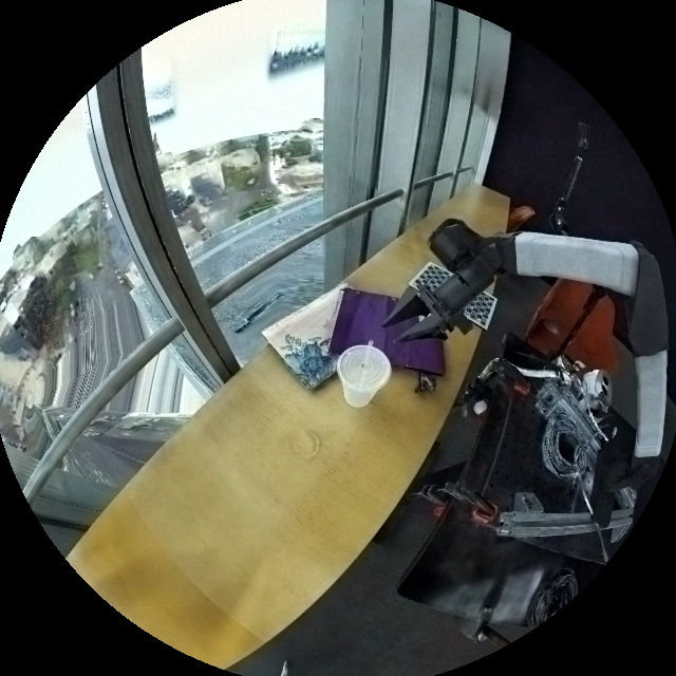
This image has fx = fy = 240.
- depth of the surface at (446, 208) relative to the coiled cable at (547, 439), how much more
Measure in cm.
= 98.7
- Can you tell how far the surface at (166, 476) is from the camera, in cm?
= 37.2
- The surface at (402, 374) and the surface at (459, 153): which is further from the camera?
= surface at (459, 153)
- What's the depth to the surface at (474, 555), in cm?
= 22.1
